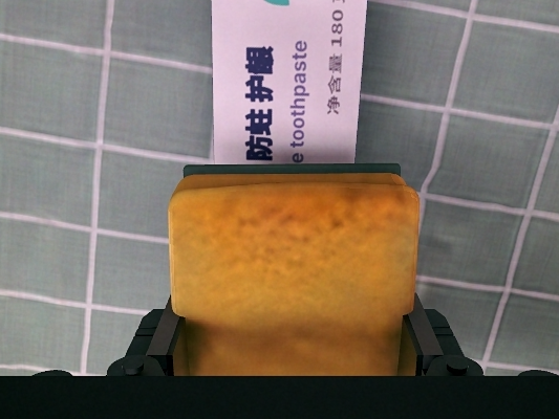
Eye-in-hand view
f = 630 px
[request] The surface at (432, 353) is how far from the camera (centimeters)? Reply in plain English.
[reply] Roughly 15.5cm.
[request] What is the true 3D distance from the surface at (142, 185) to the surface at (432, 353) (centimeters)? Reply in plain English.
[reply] About 16.1cm apart.
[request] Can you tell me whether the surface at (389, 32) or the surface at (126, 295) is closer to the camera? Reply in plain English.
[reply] The surface at (389, 32) is nearer.
